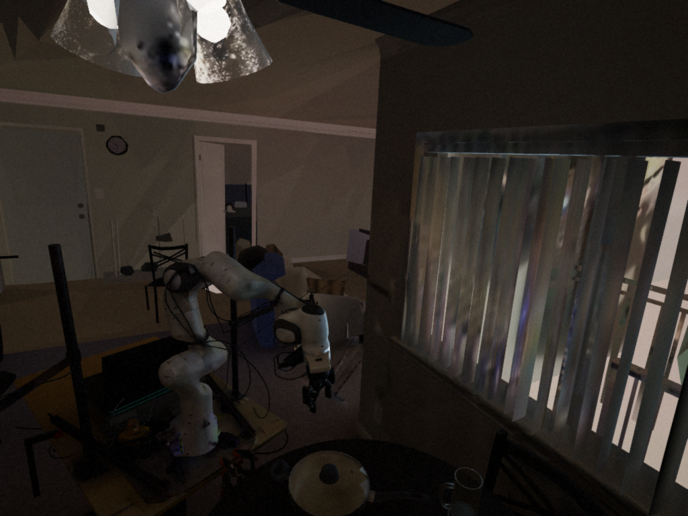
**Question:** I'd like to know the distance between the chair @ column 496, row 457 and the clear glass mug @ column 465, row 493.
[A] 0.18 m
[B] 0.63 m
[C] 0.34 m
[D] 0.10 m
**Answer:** C

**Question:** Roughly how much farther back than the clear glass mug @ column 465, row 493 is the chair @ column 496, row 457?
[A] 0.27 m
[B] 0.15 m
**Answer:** A

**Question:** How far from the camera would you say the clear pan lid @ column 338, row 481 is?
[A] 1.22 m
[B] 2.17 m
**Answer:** A

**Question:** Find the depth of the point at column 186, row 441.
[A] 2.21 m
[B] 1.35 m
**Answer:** B

